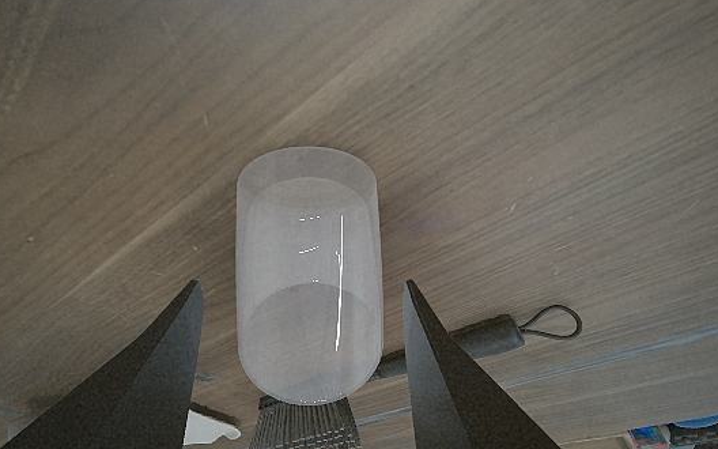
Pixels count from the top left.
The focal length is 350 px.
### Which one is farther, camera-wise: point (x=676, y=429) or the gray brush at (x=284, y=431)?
Point (x=676, y=429)

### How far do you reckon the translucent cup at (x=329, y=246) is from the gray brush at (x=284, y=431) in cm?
Approx. 30.5 cm

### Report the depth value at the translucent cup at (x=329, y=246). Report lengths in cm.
Approx. 12.5 cm

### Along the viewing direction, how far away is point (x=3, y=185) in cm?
Approx. 16.6 cm

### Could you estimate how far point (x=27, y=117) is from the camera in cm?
Approx. 14.3 cm

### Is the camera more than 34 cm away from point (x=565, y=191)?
No

